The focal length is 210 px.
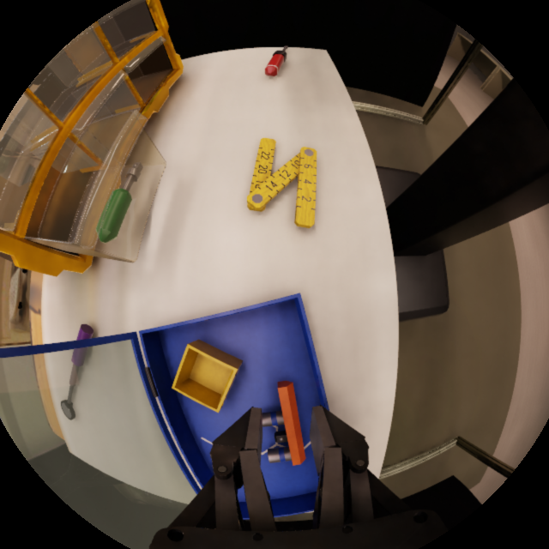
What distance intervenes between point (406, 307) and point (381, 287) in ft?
1.65

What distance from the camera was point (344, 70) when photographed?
874 mm

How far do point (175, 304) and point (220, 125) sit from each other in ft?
0.75

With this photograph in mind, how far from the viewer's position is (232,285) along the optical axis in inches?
7.73

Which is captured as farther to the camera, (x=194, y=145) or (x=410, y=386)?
(x=410, y=386)

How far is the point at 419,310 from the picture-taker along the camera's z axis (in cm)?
57.9

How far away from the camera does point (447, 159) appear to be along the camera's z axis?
0.28 meters

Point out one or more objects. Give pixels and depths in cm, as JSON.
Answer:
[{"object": "bar", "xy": [291, 425], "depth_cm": 15.8}, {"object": "ruler", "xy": [305, 216], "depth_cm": 19.2}, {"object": "bin", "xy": [202, 364], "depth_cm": 17.9}]

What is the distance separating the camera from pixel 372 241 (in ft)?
0.66

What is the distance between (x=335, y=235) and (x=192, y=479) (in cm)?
29.1

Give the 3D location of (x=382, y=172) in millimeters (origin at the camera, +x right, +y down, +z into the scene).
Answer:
(393, -371, 650)

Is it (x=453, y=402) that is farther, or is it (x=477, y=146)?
(x=453, y=402)

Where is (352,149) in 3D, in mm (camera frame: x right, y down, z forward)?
(95, -154, 220)

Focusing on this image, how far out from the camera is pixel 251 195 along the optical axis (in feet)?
0.64

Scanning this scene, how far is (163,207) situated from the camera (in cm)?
21.0

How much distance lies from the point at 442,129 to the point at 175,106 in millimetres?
1800

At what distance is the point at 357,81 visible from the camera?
94.4 cm

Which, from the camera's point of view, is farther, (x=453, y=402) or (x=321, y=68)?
(x=453, y=402)
